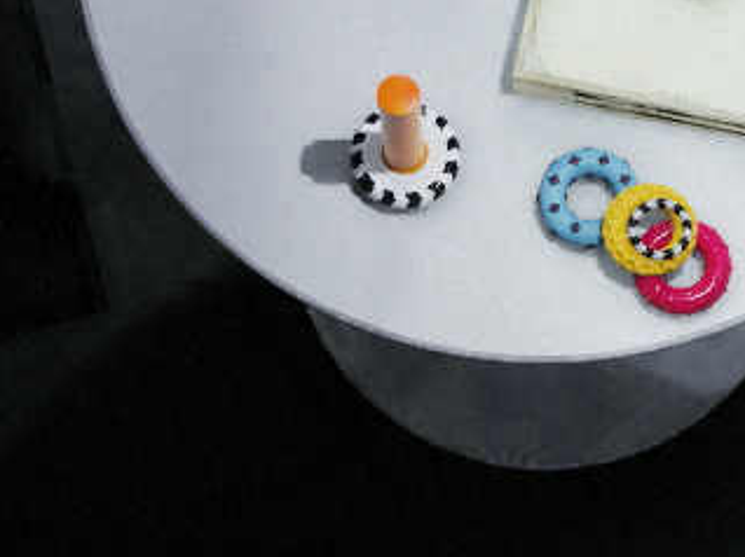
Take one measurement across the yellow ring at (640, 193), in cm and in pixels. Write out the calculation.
True size: about 8.8 cm
Edges: (650, 182), (650, 275)
Size in pixels = 275 - 182 = 93 px
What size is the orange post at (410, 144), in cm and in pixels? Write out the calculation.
True size: about 10.3 cm
Edges: (381, 203), (429, 108)
Size in pixels = sqrt((429 - 381)^2 + (203 - 108)^2) = 106 px
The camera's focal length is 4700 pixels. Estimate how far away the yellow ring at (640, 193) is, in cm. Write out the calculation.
Distance from the camera = focal length * true size / size in pixels = 4700 * 8.8 / 93 = 444.7 cm
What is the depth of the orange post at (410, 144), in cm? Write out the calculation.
Distance from the camera = focal length * true size / size in pixels = 4700 * 10.3 / 106 = 456.7 cm
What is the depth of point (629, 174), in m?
4.403
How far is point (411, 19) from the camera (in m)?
4.487
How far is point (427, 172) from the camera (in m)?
4.409
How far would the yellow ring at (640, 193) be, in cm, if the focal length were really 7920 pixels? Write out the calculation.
Distance from the camera = focal length * true size / size in pixels = 7920 * 8.8 / 93 = 749.4 cm
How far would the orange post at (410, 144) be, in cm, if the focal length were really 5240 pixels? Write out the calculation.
Distance from the camera = focal length * true size / size in pixels = 5240 * 10.3 / 106 = 509.2 cm
